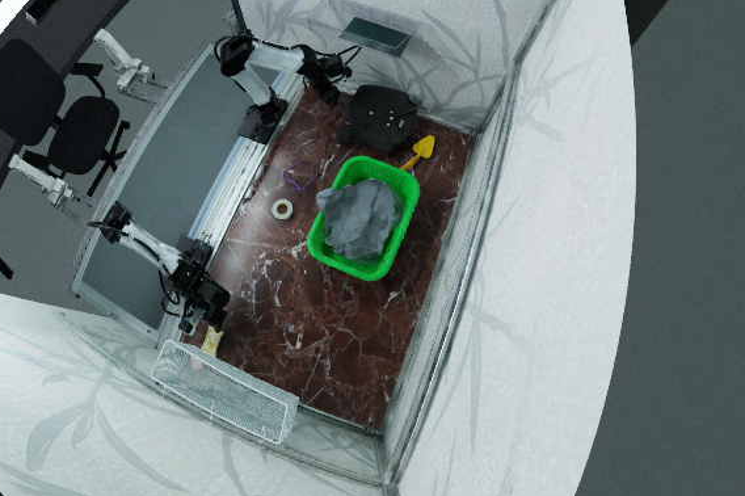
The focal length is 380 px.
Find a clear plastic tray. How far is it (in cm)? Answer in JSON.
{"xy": [340, 12], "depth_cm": 113.3}
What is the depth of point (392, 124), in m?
1.321
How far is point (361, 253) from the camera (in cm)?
116.3
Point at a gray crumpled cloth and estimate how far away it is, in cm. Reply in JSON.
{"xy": [352, 236], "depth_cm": 118.1}
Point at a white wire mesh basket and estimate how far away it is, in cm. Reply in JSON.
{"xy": [180, 360], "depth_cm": 82.3}
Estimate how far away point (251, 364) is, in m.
1.052
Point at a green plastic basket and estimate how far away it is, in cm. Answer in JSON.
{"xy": [360, 168], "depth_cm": 126.0}
